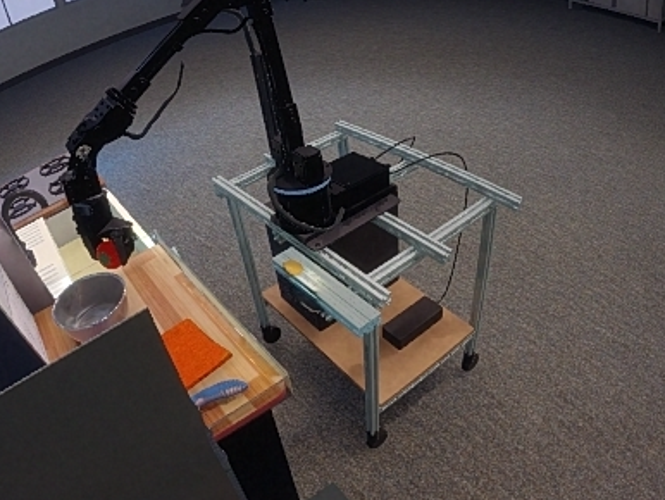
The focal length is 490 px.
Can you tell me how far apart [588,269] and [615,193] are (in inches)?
20.14

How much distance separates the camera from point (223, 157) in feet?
7.184

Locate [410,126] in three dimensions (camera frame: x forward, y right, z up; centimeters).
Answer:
(224.2, 37.7, 57.5)

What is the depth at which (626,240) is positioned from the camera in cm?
147.5

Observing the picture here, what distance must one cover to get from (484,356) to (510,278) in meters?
0.311

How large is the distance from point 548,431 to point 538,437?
1.18 inches

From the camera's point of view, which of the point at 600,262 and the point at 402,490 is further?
the point at 600,262

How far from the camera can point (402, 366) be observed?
0.978 m

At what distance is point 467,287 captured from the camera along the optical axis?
4.537 ft

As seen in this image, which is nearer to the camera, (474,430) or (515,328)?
(474,430)

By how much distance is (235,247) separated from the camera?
163.4 cm

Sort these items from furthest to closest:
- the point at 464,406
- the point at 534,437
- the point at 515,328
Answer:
the point at 515,328 → the point at 464,406 → the point at 534,437

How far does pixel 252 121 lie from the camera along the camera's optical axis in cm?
249.1

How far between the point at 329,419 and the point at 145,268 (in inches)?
22.91

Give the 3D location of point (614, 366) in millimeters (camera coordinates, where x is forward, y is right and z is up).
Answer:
(1104, 738, -282)

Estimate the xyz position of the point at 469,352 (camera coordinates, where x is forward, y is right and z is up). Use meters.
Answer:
(1.094, 0.323, -0.232)

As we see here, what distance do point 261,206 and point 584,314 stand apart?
96.2cm

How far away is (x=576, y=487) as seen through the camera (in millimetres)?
877

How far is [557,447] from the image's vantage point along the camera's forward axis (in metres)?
0.959

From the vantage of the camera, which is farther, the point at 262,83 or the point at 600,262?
the point at 600,262

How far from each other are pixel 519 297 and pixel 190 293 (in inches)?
38.94

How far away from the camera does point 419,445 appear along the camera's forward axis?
100.8cm

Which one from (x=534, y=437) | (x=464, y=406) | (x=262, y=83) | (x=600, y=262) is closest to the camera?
(x=262, y=83)
